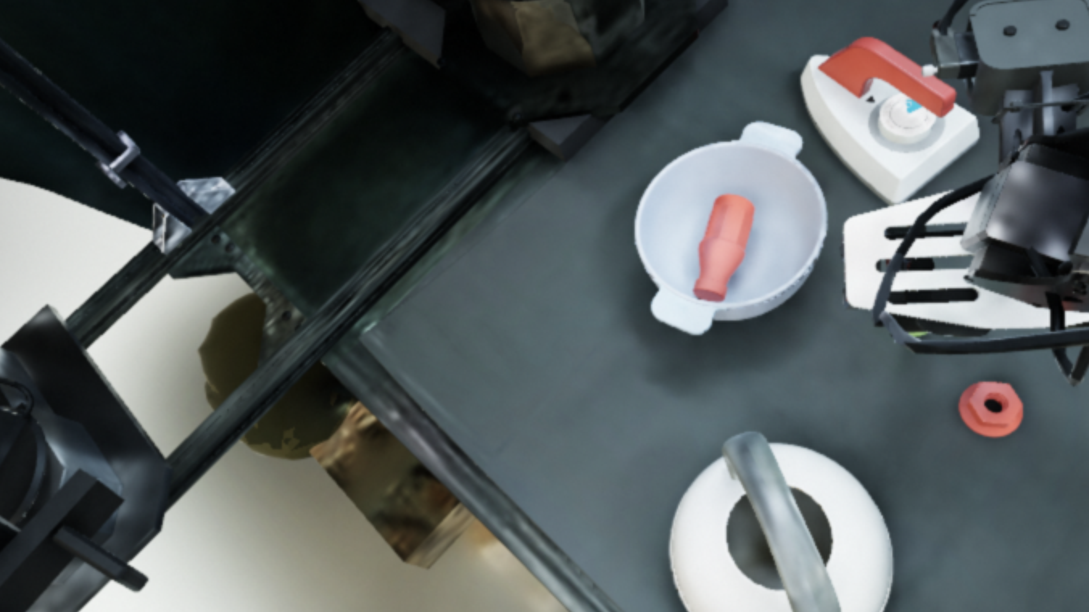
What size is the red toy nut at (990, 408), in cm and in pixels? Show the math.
Actual size ≈ 3.2 cm
Edge pixels: (990, 381), (990, 436)
Size in the image = 436 − 381 = 55 px
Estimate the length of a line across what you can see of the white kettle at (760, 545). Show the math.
Actual size ≈ 11.7 cm
Edge pixels: (680, 503), (883, 610)
Size in the image = √((883 − 680)² + (610 − 503)²) = 229 px
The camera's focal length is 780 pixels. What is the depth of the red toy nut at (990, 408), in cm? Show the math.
Depth = focal length × actual size / size in the image = 780 × 3.2 / 55 = 45.4 cm
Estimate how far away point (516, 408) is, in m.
0.534
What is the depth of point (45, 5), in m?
0.492
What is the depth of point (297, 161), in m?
0.668
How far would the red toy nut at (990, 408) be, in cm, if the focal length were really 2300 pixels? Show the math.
Depth = focal length × actual size / size in the image = 2300 × 3.2 / 55 = 133.8 cm
